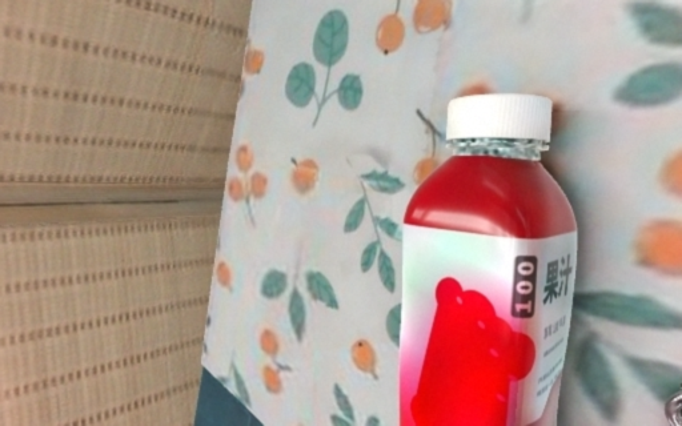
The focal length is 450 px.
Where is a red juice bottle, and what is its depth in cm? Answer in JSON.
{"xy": [505, 270], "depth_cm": 15.8}
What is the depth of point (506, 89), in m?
0.213
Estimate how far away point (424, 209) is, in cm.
17.9
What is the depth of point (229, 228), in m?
0.380
